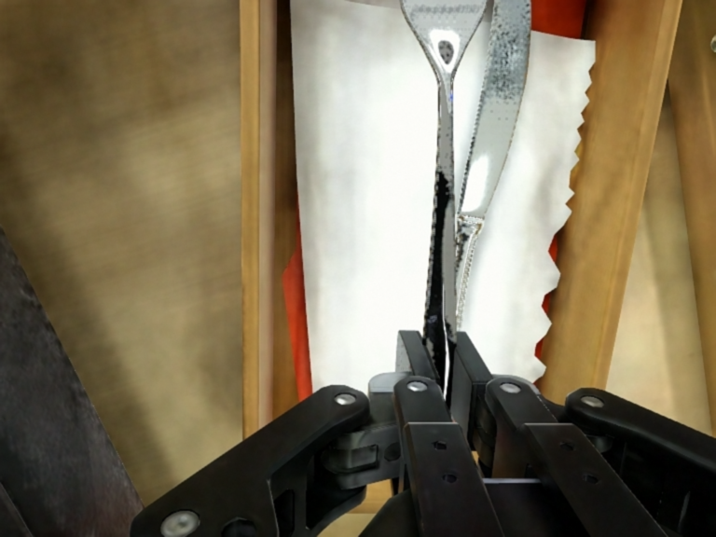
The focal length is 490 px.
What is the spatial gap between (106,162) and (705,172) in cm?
28.6

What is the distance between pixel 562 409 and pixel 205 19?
0.214 meters

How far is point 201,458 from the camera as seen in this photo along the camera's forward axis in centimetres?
27.5

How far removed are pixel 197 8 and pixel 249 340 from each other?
0.492 feet

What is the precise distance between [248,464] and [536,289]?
191 mm

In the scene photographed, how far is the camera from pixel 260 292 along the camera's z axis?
19.4 centimetres

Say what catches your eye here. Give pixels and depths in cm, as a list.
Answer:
- fork (439, 31): 14.3 cm
- table knife (513, 65): 21.8 cm

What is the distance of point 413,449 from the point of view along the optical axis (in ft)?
0.296

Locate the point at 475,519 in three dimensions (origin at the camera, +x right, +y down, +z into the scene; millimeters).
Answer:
(18, 38, 74)

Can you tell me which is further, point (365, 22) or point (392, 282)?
point (392, 282)

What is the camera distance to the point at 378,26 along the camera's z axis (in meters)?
0.214

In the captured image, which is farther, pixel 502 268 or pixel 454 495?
pixel 502 268

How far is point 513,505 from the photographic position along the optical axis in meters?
0.086

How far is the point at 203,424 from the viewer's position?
270 millimetres

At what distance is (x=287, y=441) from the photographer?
98 millimetres

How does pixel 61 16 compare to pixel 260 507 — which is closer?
pixel 260 507

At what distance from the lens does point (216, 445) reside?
0.898ft

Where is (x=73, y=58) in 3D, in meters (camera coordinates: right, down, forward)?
(-0.129, -0.095, 0.220)
